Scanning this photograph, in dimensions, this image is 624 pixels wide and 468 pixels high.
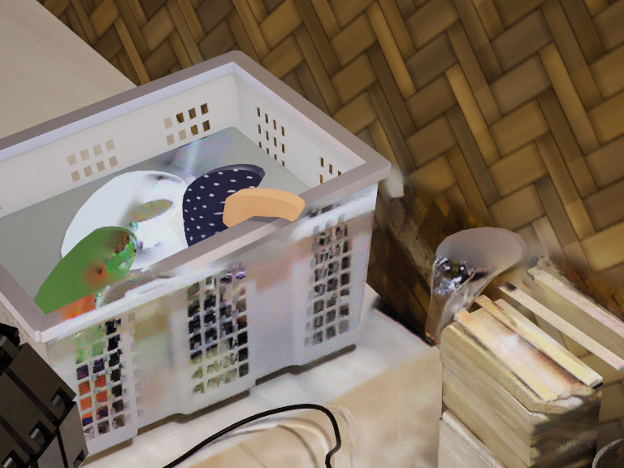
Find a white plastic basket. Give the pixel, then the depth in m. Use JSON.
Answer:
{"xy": [235, 262], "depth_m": 1.742}

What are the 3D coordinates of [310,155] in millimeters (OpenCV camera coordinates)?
(-1, -73, 1880)

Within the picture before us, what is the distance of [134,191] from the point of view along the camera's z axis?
1.849 metres

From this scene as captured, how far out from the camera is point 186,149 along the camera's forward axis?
193.3 centimetres

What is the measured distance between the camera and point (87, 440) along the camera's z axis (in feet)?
5.794

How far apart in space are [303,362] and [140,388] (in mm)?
176

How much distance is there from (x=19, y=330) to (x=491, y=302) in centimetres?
40.3

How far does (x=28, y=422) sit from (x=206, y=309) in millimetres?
357

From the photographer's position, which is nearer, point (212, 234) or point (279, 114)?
point (212, 234)

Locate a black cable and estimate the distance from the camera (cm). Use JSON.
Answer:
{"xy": [327, 413], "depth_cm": 177.1}

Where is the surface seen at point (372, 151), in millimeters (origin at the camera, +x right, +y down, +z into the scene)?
(54, -74, 1803)

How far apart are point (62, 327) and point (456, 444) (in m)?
0.335

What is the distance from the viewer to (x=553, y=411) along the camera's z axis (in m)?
1.543

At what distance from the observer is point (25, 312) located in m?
1.650

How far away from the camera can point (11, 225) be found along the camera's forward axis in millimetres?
1849

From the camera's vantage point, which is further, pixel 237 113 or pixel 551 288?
pixel 237 113

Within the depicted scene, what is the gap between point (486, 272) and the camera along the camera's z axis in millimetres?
1612

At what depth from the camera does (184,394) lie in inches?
70.99

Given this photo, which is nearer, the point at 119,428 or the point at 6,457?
the point at 6,457
